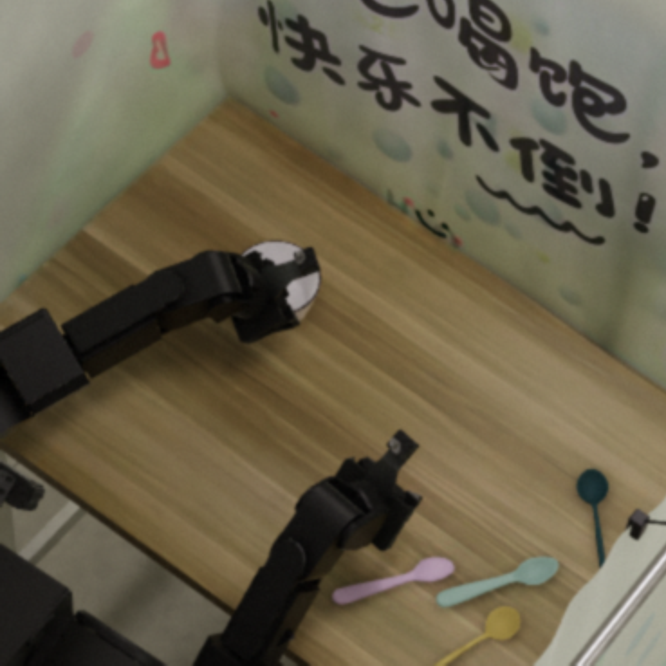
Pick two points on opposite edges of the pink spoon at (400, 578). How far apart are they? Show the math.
Real size ~ 15.4 cm
Edges: (334, 601), (450, 562)
Apparent size = sqrt((450 - 334)**2 + (601 - 562)**2) = 122 px
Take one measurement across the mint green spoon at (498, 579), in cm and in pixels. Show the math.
Real size ~ 15.6 cm
Edges: (437, 595), (557, 565)
Apparent size = sqrt((557 - 437)**2 + (595 - 565)**2) = 124 px
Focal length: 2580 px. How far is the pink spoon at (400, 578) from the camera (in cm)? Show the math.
Distance = focal length * real size / apparent size = 2580 * 15.4 / 122 = 325.7 cm
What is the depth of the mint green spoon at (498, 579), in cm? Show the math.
Distance = focal length * real size / apparent size = 2580 * 15.6 / 124 = 324.6 cm
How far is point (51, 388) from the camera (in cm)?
304.5
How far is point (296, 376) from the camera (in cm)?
330.9
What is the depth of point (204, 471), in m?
3.215
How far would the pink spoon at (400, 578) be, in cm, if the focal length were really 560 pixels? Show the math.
Distance = focal length * real size / apparent size = 560 * 15.4 / 122 = 70.7 cm
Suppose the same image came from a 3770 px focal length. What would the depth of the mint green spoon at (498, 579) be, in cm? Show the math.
Distance = focal length * real size / apparent size = 3770 * 15.6 / 124 = 474.3 cm
